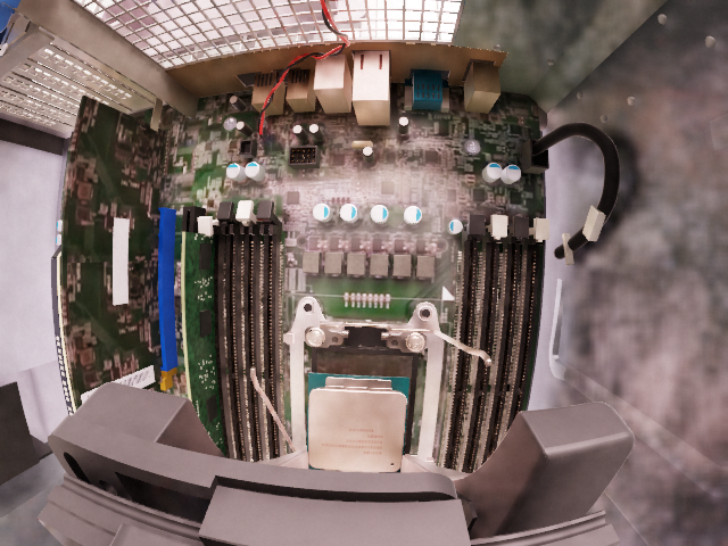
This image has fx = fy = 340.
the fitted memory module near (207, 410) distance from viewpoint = 14.9 cm
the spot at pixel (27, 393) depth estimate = 19.2 cm
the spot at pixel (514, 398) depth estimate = 15.0 cm
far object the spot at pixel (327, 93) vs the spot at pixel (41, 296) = The spot at pixel (41, 296)
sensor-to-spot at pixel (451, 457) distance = 15.6 cm
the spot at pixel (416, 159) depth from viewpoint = 15.6 cm
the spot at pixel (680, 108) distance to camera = 5.7 cm
